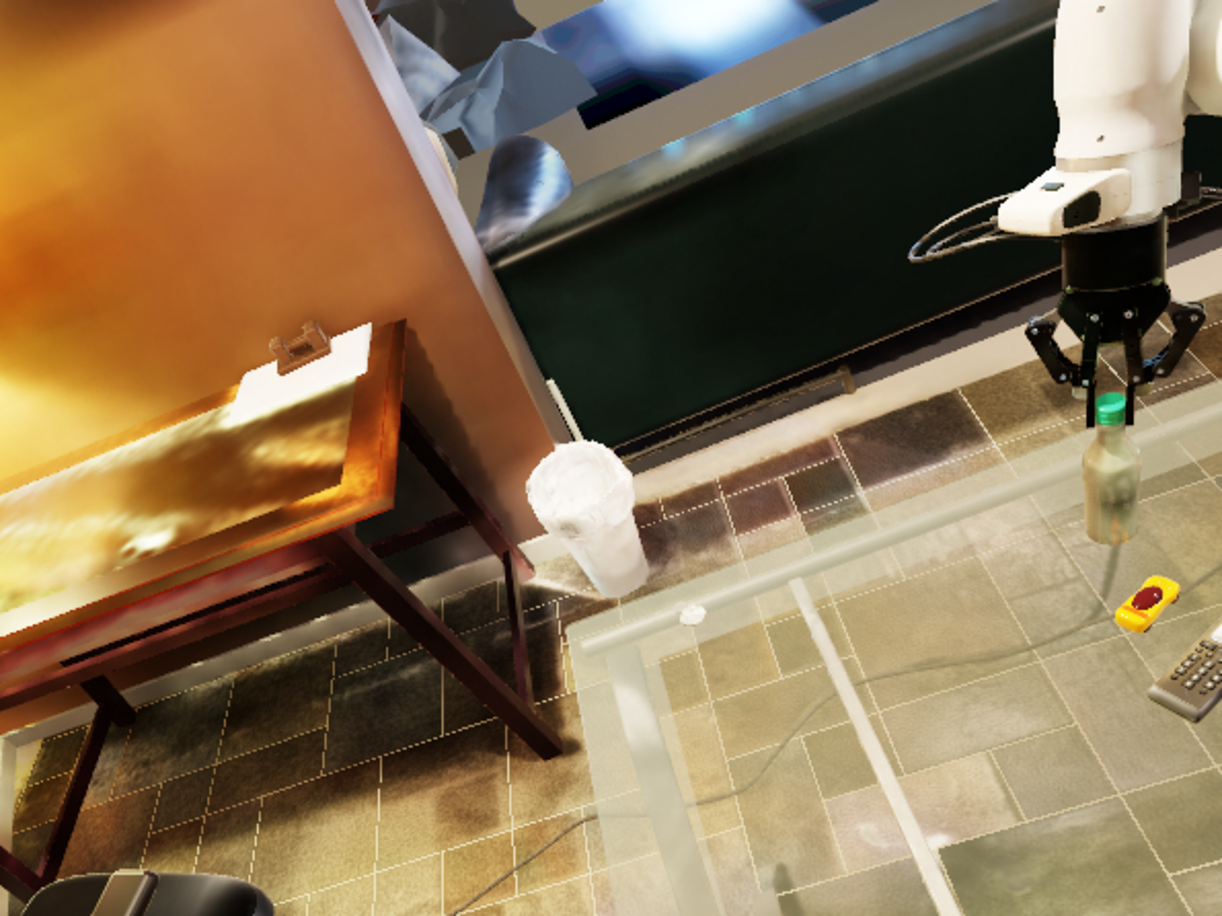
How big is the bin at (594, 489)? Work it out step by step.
True span ≈ 36.0 cm
Edges: (550, 454), (647, 575)
Apparent span = sqrt((647 - 550)^2 + (575 - 454)^2) = 155 px
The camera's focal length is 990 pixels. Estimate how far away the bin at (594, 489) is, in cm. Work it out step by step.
Distance from the camera = focal length * true span / apparent span = 990 * 36.0 / 155 = 229.9 cm
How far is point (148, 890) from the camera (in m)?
1.293
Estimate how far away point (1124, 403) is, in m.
0.855
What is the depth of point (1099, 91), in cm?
71.9
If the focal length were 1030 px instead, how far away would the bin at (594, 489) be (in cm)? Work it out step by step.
Distance from the camera = focal length * true span / apparent span = 1030 * 36.0 / 155 = 239.2 cm
